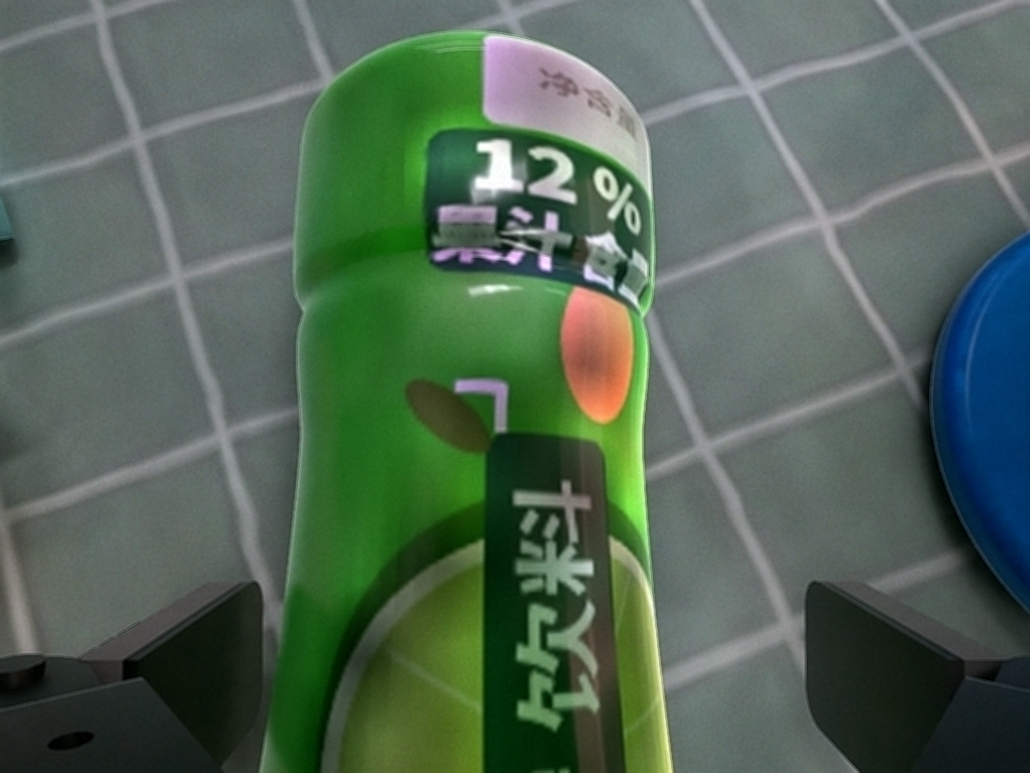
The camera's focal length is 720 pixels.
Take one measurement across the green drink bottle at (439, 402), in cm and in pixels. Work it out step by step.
Physical span ≈ 5.3 cm
Opposite edges: (298, 402), (644, 402)
Span in the image = 644 - 298 = 346 px
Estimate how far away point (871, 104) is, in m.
0.178
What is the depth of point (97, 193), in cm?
16.9
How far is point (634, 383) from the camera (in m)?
0.111
